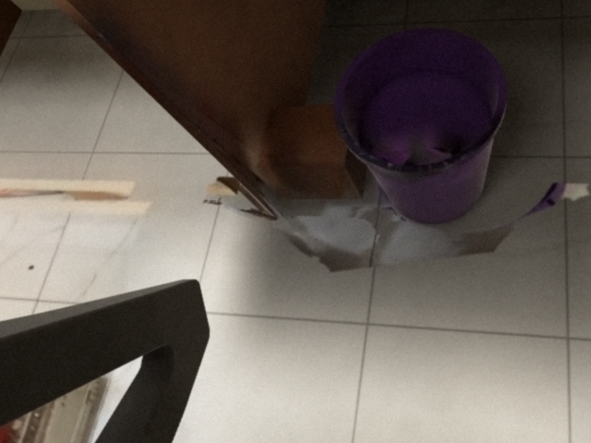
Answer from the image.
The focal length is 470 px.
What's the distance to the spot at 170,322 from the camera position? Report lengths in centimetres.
Approx. 9.2 cm.
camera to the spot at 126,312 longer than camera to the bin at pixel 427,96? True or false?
False.
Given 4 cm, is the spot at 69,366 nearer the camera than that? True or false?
False.
